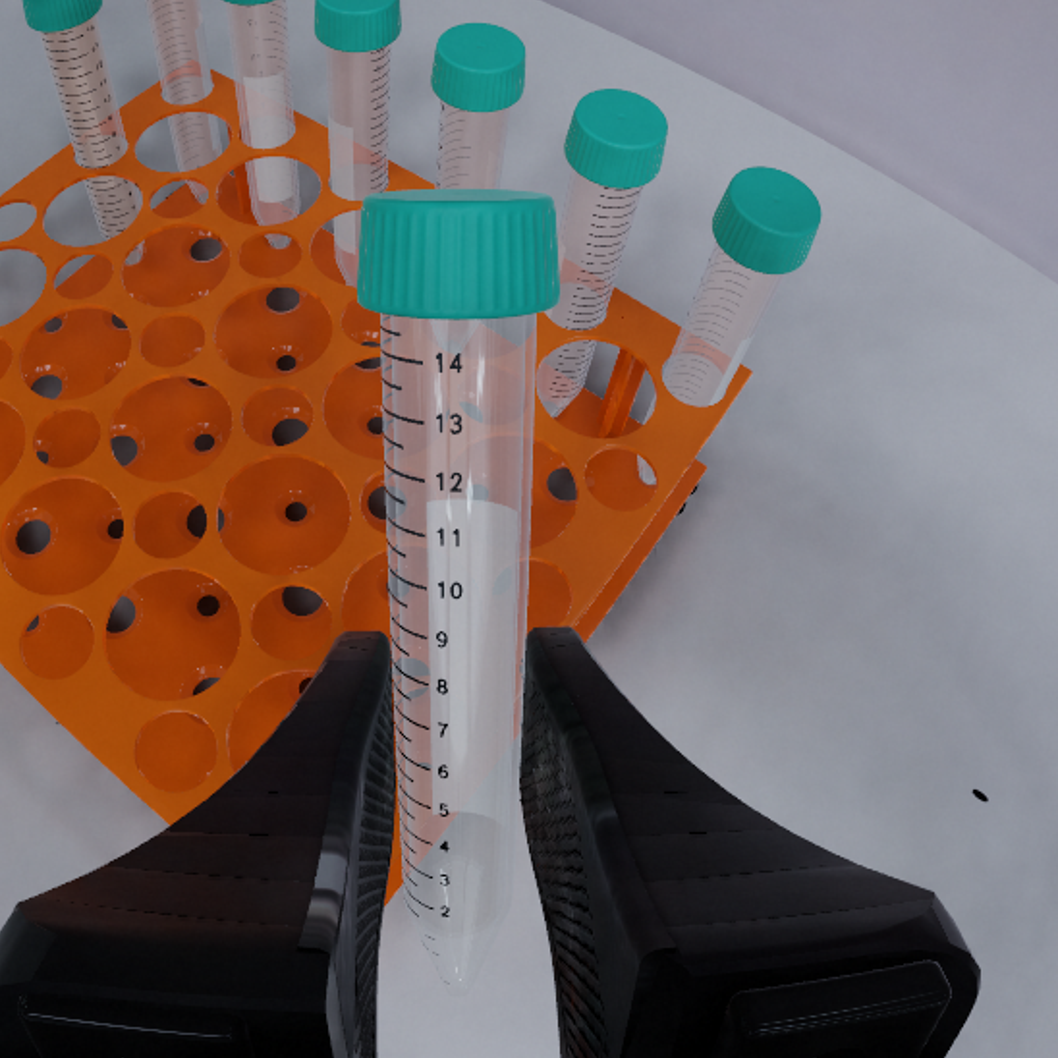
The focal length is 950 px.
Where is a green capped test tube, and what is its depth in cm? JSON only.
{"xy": [74, 68], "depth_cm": 22.8}
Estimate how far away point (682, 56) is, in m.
0.405
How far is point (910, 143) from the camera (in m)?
0.357
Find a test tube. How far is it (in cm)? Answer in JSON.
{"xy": [460, 506], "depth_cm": 9.8}
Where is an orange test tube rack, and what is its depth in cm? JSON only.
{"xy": [141, 667], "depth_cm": 23.5}
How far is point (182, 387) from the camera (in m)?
0.279
